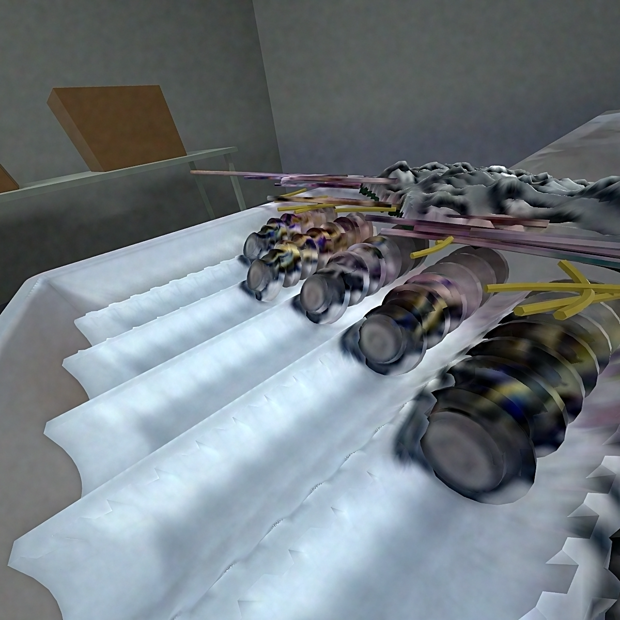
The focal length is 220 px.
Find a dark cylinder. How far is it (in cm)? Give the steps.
Position in the image: (395, 328)
Edges: (407, 279), (453, 330)
Size in pixels = √((453 - 407)² + (330 - 279)²) = 69 px
True size ≈ 2.4 cm
Distance from the camera = focal length · true size / size in pixels = 220 · 2.4 / 69 = 7.7 cm
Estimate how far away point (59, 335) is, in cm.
9.3
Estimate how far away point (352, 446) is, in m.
0.06
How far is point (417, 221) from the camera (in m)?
0.08
